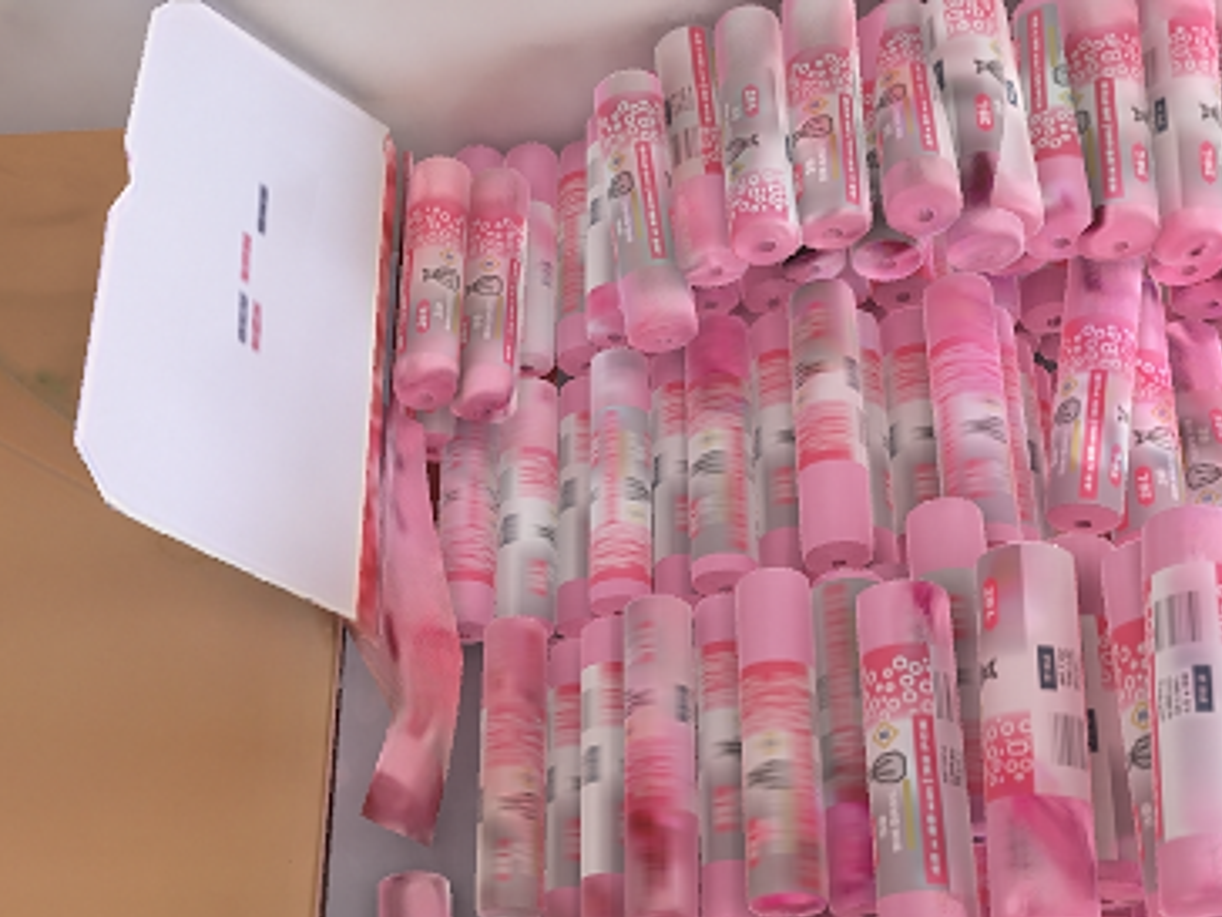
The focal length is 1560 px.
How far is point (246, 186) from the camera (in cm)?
64.2
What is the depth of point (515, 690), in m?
0.60
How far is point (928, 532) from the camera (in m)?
0.54
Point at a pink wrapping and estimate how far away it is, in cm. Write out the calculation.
Pixel: (417, 639)
Opposite edges: (390, 494), (420, 843)
Apparent size = sqrt((420 - 390)^2 + (843 - 494)^2) = 350 px
Actual size: about 14.9 cm
Depth = focal length * actual size / apparent size = 1560 * 14.9 / 350 = 66.4 cm
